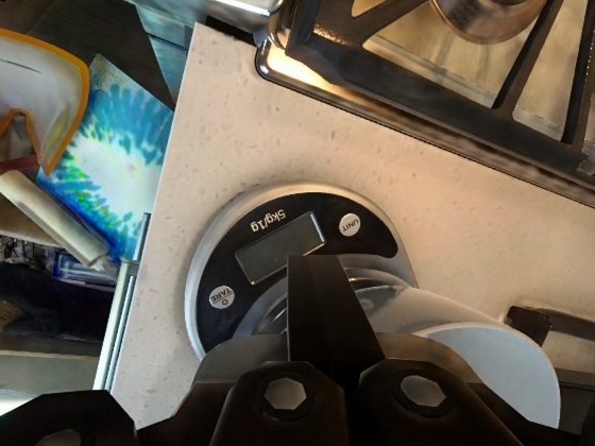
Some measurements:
pixel (468, 102) depth (from camera)	18.6 cm
the drawer located at (118, 304) depth (from camera)	26.7 cm
the panel located at (173, 66) depth (from camera)	33.9 cm
the dark oven mitt located at (39, 302) depth (from camera)	73.0 cm
the rolling pin located at (74, 234) depth (from camera)	69.4 cm
pixel (444, 97) depth (from camera)	18.3 cm
